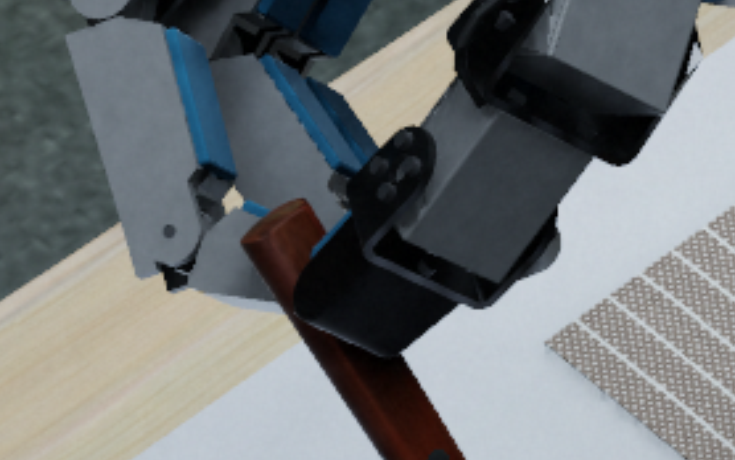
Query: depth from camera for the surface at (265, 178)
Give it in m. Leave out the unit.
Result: 1.157
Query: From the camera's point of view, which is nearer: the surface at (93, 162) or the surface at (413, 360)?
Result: surface at (413, 360)
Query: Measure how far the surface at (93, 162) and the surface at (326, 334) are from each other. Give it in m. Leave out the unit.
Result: 1.442
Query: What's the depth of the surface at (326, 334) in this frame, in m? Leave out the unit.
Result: 1.106
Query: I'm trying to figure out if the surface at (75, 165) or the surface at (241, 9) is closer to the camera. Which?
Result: surface at (241, 9)
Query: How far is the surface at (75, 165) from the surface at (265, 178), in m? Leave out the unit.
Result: 1.390
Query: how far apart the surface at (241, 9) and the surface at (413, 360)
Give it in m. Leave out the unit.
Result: 0.349
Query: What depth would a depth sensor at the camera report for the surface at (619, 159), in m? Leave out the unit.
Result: 1.076
